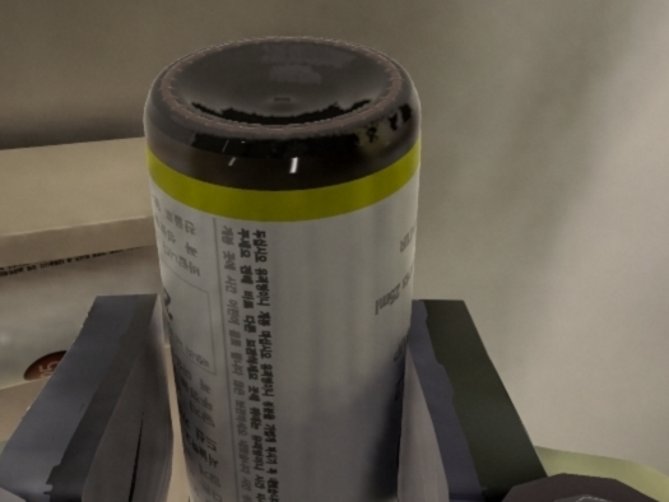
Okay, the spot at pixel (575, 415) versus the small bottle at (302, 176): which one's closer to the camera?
the small bottle at (302, 176)
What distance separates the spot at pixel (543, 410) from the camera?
30 cm
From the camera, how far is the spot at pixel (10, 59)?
14 cm
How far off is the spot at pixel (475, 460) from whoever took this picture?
7 cm
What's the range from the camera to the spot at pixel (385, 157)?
7 cm
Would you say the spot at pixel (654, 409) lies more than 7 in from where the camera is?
yes
